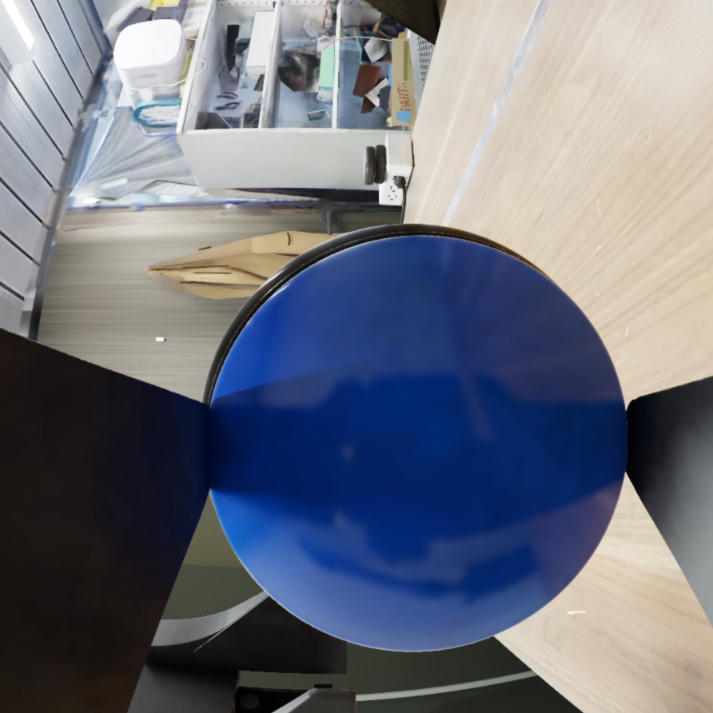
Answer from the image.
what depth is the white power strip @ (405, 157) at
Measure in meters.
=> ~0.819 m
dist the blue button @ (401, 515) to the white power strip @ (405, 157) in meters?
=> ~0.835 m
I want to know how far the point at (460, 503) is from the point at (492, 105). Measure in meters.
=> ~0.438 m
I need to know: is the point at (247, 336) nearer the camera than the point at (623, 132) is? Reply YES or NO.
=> YES
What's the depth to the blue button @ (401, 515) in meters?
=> ~0.070 m
